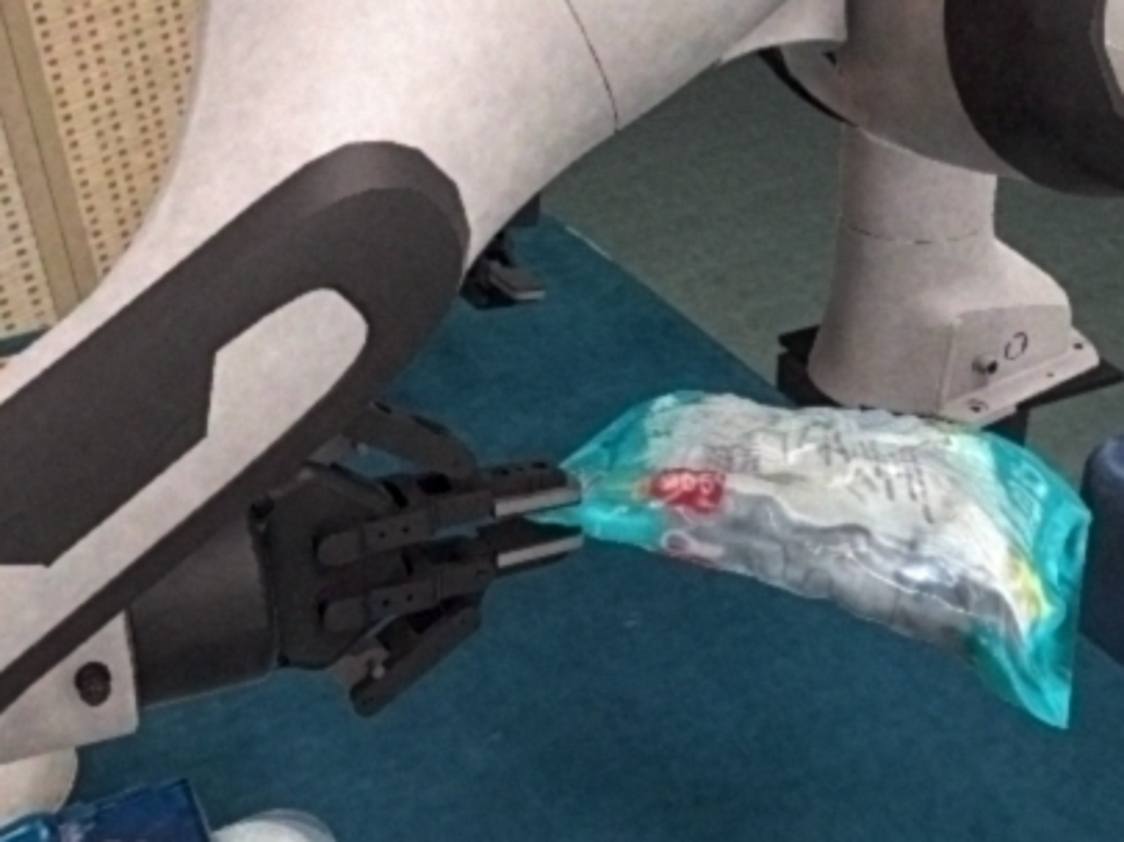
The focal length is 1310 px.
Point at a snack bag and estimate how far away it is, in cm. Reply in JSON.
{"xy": [1017, 558], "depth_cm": 50.6}
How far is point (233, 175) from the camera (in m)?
0.292
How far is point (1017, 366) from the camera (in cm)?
100.6
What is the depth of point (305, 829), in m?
0.612
